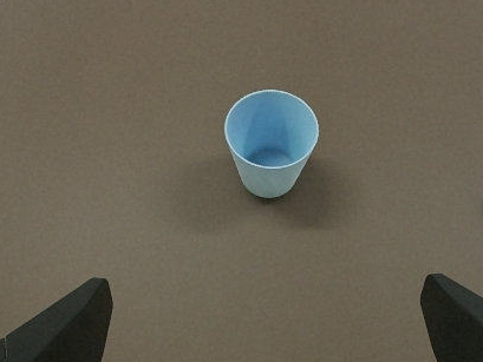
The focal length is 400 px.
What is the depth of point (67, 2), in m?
0.549
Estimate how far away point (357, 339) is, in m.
0.314
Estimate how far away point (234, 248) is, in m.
0.356
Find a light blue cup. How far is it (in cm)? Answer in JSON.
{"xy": [281, 120], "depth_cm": 36.4}
